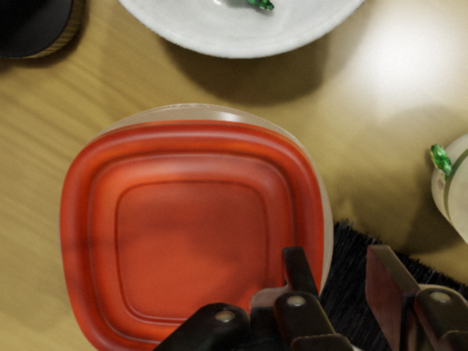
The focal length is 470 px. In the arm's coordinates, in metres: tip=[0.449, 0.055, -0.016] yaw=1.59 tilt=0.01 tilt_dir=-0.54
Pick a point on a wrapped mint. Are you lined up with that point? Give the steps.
Wrapped mint: at (444, 164)
Going straight down, the gripper lands at: (319, 239)
Error right in the image ≈ 0.077 m
Error up in the image ≈ 0.016 m
Image right, in the arm's axes = (cos(yaw), sin(yaw)) = (cos(1.59), sin(1.59)) = (-0.019, 1.000)
Image up, in the arm's axes = (-sin(yaw), cos(yaw)) = (-1.000, -0.019)
Move = error right × image right + error up × image up = 0.077 × (-0.019, 1.000) + 0.016 × (-1.000, -0.019) = (-0.017, 0.077) m
Target = tip + move = (0.449, 0.055) + (-0.017, 0.077) = (0.432, 0.132) m
Length of the move = √((-0.017)² + 0.077²) = 0.079 m
Lined up (within 0.02 m)? 0.079 ≥ 0.02, so no
